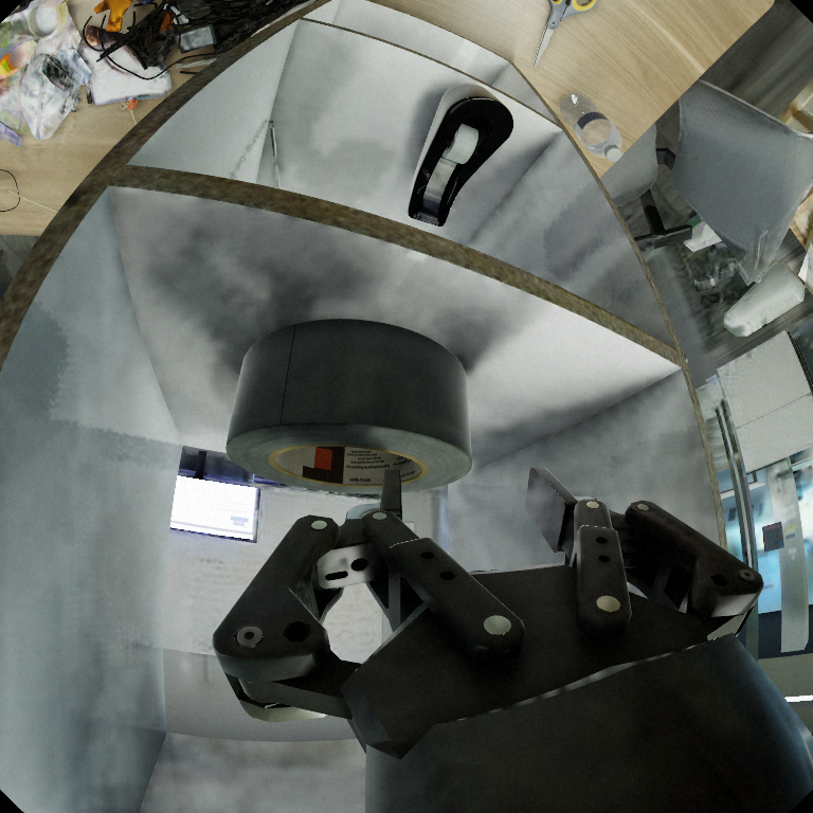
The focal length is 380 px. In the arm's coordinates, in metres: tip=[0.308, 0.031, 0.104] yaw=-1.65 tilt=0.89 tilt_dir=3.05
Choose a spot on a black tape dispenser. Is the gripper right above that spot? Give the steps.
Black tape dispenser: pixel (484, 105)
Spot straight below the gripper: (463, 456)
Gap right in the image ≈ 0.035 m
Gap up in the image ≈ 0.048 m
Image right, in the arm's axes = (cos(yaw), sin(yaw)) = (cos(-1.65), sin(-1.65)) = (-0.079, -0.997)
Image up, in the arm's axes = (-sin(yaw), cos(yaw)) = (0.997, -0.079)
Move = gap right × image right + gap up × image up = 0.035 × (-0.079, -0.997) + 0.048 × (0.997, -0.079) = (0.045, -0.039) m
Goal = tip + move = (0.308, 0.031) + (0.045, -0.039) = (0.353, -0.008) m
Distance to move = √(0.045² + (-0.039)²) = 0.060 m
Lined up (within 0.02 m)? 0.060 ≥ 0.02, so no
